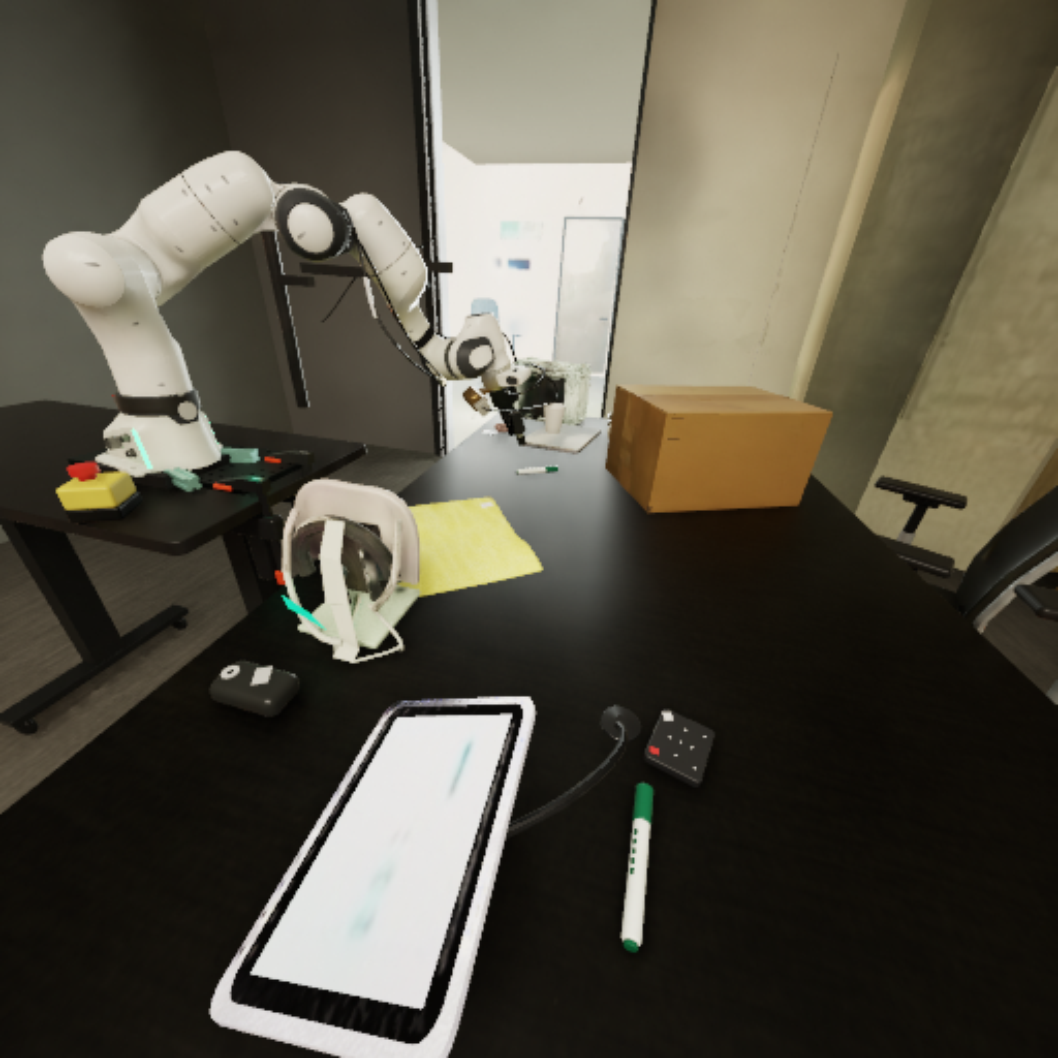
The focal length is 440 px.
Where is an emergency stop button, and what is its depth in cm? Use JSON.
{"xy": [91, 499], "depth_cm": 70.6}
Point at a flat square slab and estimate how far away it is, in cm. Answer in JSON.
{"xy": [585, 437], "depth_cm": 164.9}
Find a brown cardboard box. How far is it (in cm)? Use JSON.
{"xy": [709, 426], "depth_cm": 104.3}
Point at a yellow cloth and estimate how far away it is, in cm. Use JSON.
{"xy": [484, 544], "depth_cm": 95.4}
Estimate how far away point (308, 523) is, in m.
0.65
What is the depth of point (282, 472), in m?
0.92
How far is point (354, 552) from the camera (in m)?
0.73
